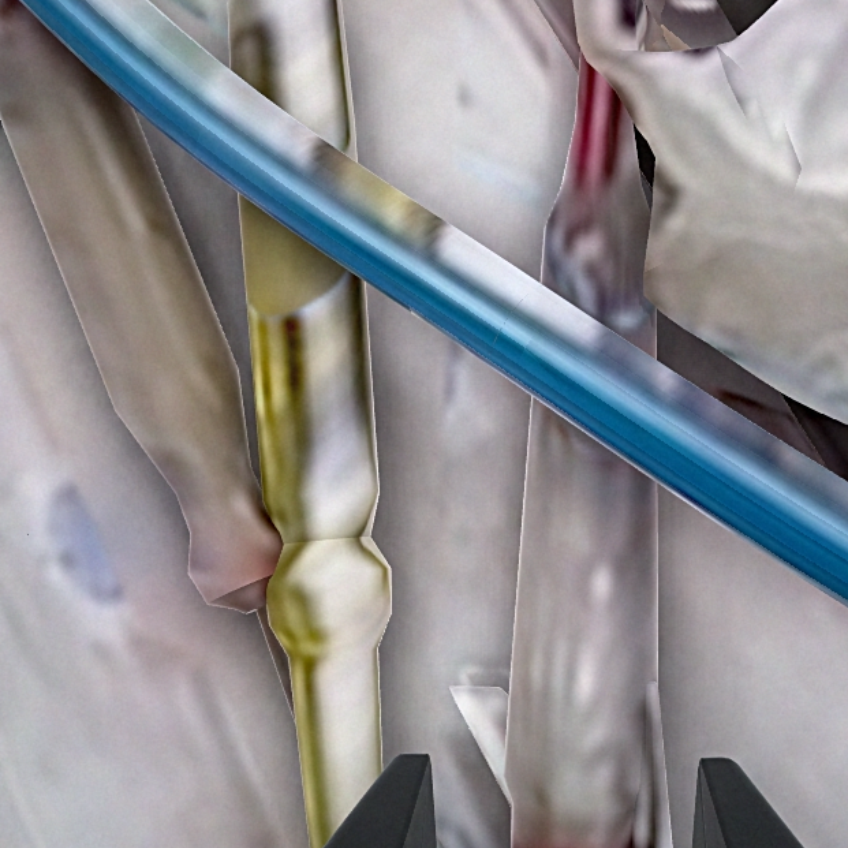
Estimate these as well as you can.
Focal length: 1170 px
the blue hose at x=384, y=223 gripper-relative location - Left 0.020 m, up 0.043 m, forward 0.039 m.
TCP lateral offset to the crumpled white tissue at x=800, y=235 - Right 0.025 m.
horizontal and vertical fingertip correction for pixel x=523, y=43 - Left 0.006 m, up 0.055 m.
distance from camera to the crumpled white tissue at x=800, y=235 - 0.124 m.
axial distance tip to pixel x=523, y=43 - 0.077 m.
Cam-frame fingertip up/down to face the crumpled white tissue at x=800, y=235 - Up.
